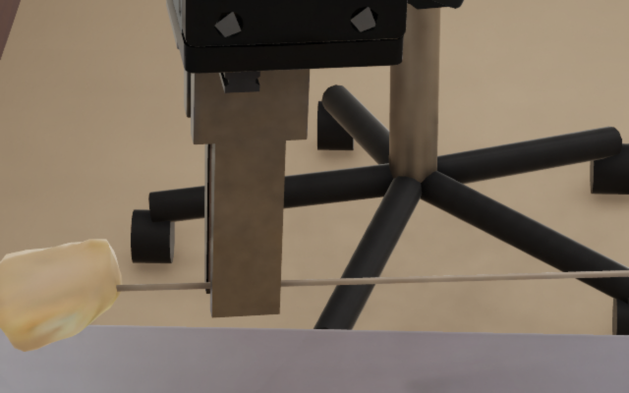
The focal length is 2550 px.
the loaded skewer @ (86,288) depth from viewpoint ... 0.59 m.
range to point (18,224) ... 2.43 m.
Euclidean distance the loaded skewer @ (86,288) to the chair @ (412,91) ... 1.68 m.
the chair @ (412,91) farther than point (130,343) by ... 1.50 m.
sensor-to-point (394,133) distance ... 2.29 m.
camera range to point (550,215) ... 2.44 m.
